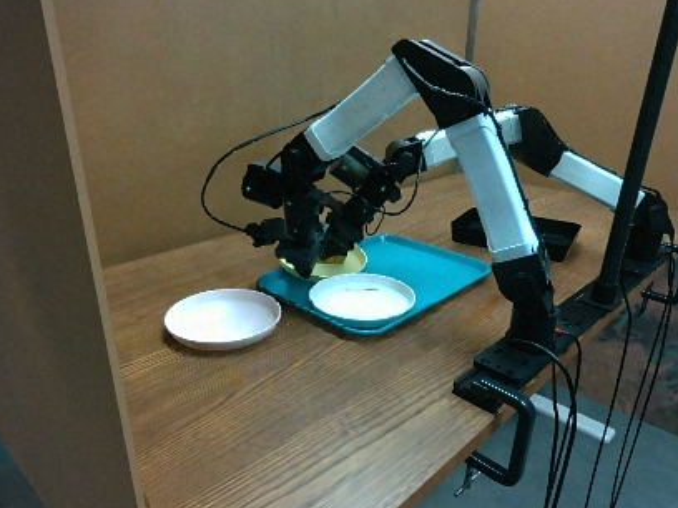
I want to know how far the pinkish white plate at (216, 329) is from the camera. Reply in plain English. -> By my estimate, the pinkish white plate at (216, 329) is 81.5 cm from the camera.
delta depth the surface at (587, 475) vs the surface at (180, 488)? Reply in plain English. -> Along the optical axis, the surface at (587, 475) lies beyond the surface at (180, 488) by 98.6 cm.
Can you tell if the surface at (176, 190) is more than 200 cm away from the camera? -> no
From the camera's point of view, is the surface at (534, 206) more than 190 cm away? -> no
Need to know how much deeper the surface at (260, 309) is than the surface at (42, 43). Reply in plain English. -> The depth offset of the surface at (260, 309) relative to the surface at (42, 43) is 63.3 cm.
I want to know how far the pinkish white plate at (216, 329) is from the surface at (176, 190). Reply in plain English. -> The segment joining the pinkish white plate at (216, 329) and the surface at (176, 190) has a length of 46.0 cm.
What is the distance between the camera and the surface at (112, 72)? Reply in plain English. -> The camera is separated from the surface at (112, 72) by 99.9 cm.
